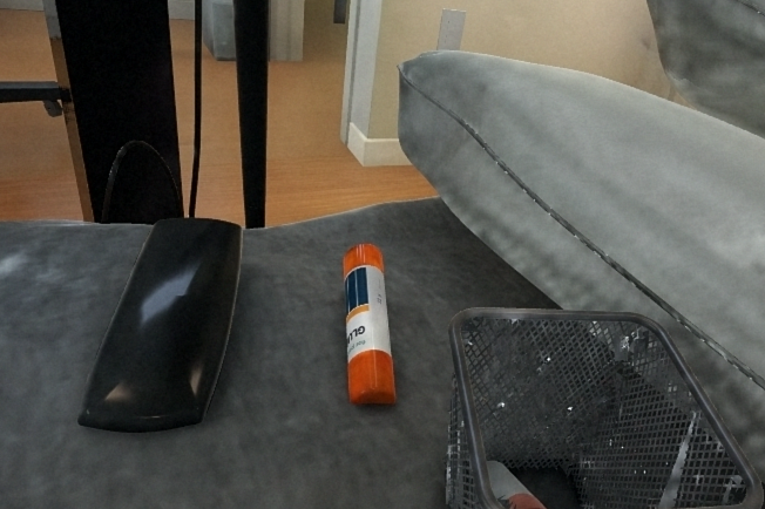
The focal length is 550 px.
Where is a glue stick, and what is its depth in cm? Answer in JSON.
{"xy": [358, 270], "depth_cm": 35.4}
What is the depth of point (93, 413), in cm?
26.6
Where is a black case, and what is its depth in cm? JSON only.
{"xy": [176, 384], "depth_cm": 28.3}
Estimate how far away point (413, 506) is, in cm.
27.0
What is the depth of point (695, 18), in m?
0.487
